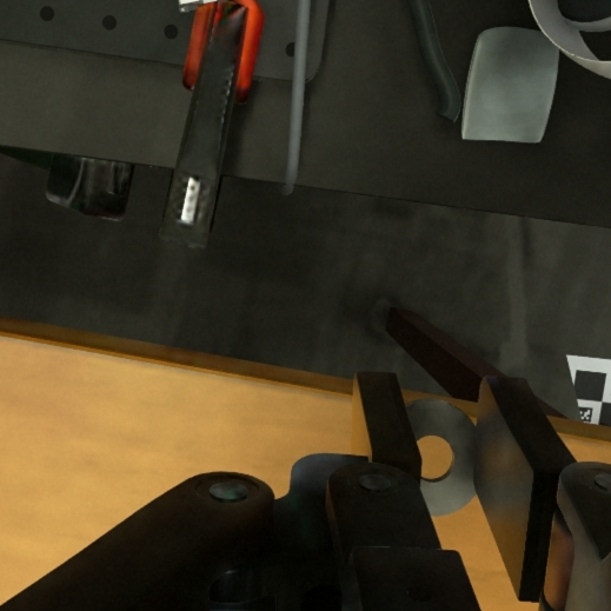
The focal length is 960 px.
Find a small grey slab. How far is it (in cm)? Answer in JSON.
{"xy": [495, 87], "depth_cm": 43.3}
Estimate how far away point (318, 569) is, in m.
0.12
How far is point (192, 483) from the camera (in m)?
0.12
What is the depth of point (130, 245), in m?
1.15
